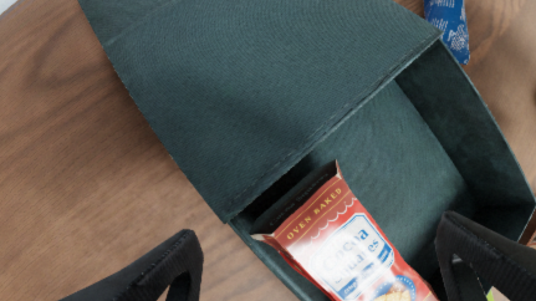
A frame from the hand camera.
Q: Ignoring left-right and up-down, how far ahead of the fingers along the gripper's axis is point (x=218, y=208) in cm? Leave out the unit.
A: 3.7
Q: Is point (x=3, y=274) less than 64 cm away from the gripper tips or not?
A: Yes
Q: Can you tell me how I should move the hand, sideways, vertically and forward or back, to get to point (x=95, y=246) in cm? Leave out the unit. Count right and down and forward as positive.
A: (-15.7, 7.3, 5.1)
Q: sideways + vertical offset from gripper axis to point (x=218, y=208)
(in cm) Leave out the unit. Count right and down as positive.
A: (-4.5, 1.6)
